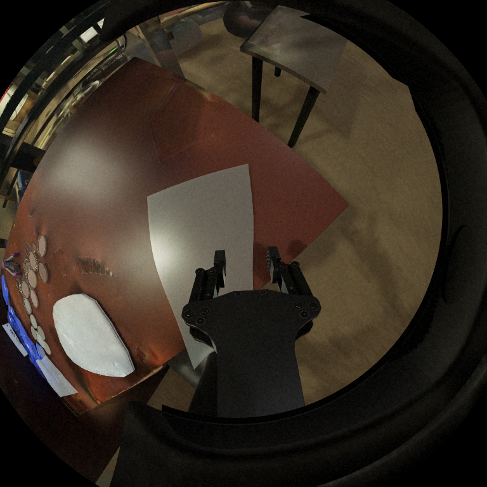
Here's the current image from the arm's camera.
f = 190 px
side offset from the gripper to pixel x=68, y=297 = left: 30.0 centimetres
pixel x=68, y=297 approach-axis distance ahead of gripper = 0.5 centimetres
